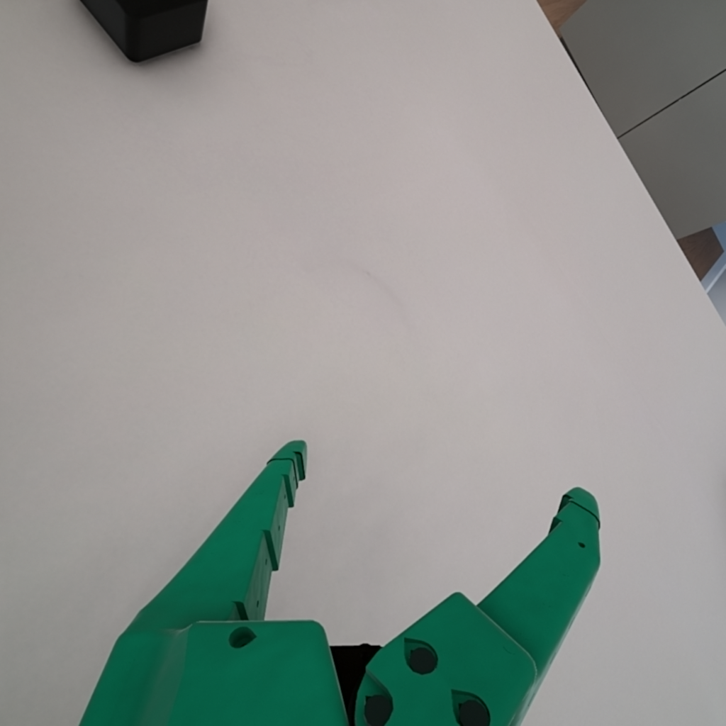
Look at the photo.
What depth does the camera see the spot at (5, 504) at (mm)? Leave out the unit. 167
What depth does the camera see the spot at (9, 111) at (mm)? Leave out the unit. 188
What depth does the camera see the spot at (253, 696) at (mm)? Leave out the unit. 67
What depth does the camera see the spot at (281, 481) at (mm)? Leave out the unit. 125
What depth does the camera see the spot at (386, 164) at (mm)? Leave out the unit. 274
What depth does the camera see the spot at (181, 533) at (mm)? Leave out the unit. 192
